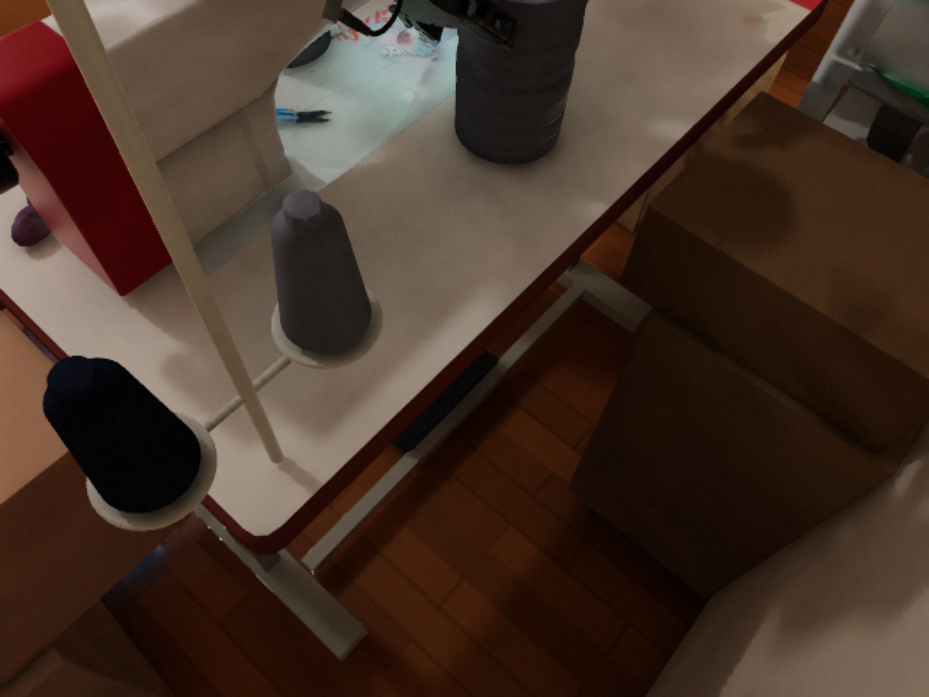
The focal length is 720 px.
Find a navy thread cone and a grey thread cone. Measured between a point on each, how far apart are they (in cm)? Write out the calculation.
Navy thread cone: pixel (158, 468), depth ≈ 43.5 cm
Grey thread cone: pixel (317, 289), depth ≈ 47.2 cm
Difference in the image plane ≈ 14.1 cm
Depth difference = 47.2 - 43.5 = 3.7 cm
Straight-line distance = sqrt(difference in the image plane^2 + depth difference^2) = sqrt(14.1^2 + 3.7^2) = 14.6 cm
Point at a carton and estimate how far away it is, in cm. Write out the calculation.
Pixel: (832, 243)
Opposite edges: (749, 369), (889, 158)
Size in the image = sqrt((889 - 749)^2 + (369 - 158)^2) = 253 px
True size ≈ 29.6 cm
Depth = focal length * true size / size in the image = 720 * 29.6 / 253 = 84.2 cm
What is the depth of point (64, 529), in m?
0.741
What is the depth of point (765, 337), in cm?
81.1
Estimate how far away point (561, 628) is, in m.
1.312
